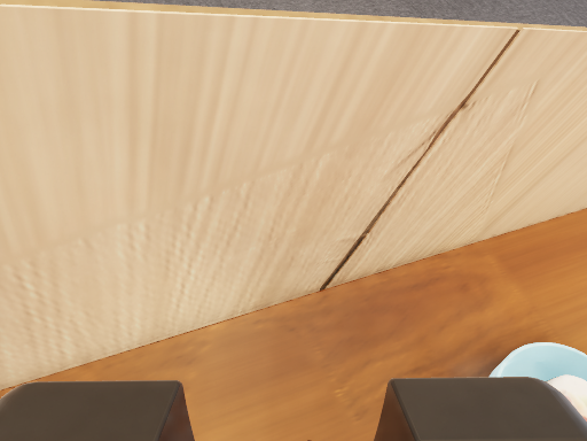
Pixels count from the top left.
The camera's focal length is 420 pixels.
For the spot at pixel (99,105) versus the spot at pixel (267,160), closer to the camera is the spot at pixel (99,105).
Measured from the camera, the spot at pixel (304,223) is 18.9 cm away.
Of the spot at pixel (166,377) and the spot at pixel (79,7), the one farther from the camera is the spot at pixel (166,377).
